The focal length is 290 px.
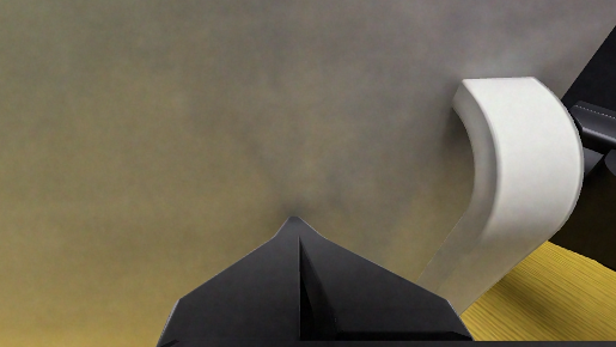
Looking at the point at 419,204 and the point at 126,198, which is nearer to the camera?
the point at 126,198

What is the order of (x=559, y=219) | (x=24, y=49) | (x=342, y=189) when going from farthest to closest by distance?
(x=342, y=189) → (x=559, y=219) → (x=24, y=49)

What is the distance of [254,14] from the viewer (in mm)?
64

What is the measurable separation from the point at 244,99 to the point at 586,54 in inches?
3.70

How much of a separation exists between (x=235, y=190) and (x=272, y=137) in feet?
0.087

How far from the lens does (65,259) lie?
0.114m

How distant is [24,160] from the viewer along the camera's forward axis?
0.079m

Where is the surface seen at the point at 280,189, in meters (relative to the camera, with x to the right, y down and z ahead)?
(-0.011, 0.006, 0.104)

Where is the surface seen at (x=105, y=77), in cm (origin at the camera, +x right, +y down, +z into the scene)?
(-5.1, -2.4, 6.7)

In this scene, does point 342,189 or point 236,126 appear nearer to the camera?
point 236,126

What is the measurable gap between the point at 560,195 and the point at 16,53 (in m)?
0.134

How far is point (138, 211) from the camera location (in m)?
0.100

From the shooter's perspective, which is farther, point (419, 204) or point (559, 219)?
point (419, 204)

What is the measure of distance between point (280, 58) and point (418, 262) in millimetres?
131

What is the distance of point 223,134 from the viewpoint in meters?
0.084

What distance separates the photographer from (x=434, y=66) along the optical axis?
0.080 metres

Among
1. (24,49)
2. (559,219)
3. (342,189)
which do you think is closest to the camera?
(24,49)

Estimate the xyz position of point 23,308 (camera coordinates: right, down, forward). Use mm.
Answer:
(-151, 71, 137)

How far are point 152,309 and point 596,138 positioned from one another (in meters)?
0.260

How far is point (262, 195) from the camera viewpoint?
0.104 meters

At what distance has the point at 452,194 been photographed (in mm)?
120

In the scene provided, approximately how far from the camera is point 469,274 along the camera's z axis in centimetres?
9.6

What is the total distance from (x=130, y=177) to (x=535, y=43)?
0.402 feet
